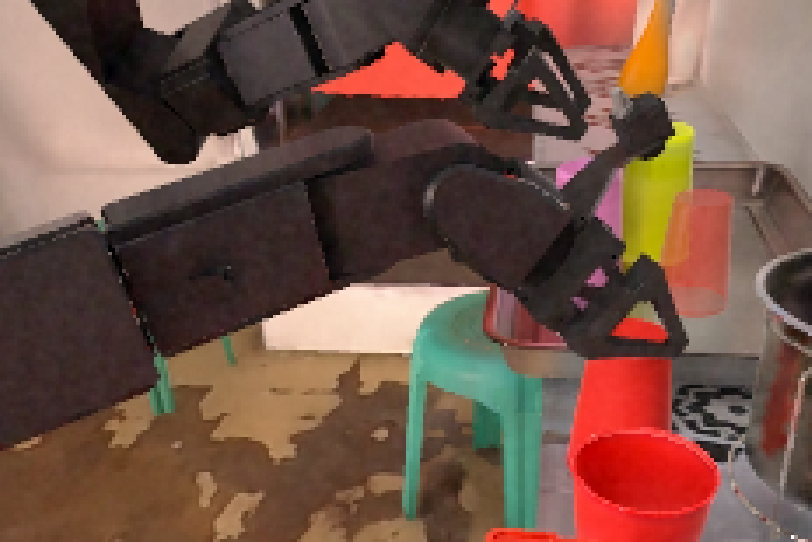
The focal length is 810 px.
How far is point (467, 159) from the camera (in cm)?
43.3
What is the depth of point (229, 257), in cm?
41.7
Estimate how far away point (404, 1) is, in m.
0.636
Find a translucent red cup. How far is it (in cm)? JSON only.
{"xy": [698, 257], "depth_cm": 74.9}
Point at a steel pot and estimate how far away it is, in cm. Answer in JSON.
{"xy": [806, 424], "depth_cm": 48.9}
